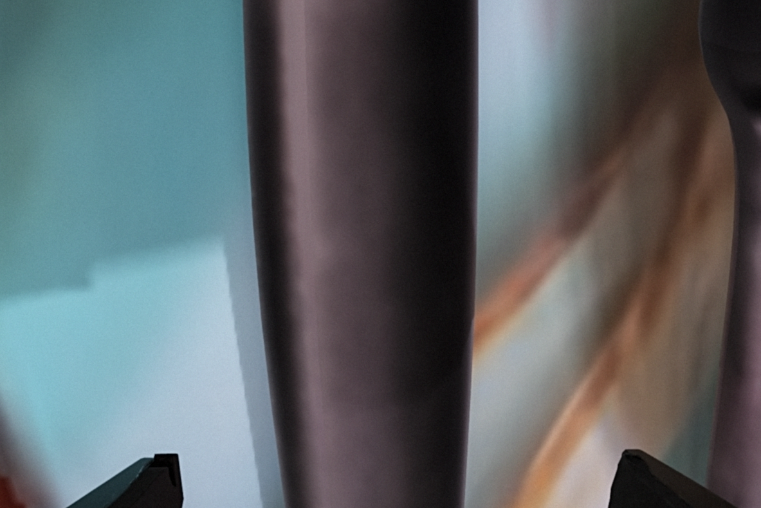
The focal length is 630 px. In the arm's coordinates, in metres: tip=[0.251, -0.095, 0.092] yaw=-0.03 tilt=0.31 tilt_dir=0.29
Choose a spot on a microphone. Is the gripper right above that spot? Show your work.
Microphone: at (395, 151)
Going straight down, the gripper lands at: (362, 414)
Gap right in the picture ~ 0.006 m
Gap up in the picture ~ 0.046 m
Picture right, in the arm's axes = (cos(yaw), sin(yaw)) = (cos(-0.03), sin(-0.03)) = (1.000, -0.030)
Picture up, in the arm's axes = (-sin(yaw), cos(yaw)) = (0.030, 1.000)
Move = gap right * picture right + gap up * picture up = 0.006 * (1.000, -0.030) + 0.046 * (0.030, 1.000) = (0.007, 0.046) m
Goal = tip + move = (0.251, -0.095) + (0.007, 0.046) = (0.258, -0.049) m
Distance to move = sqrt(0.007**2 + 0.046**2) = 0.047 m
Lined up (within 0.02 m)? 0.047 >= 0.02, so no
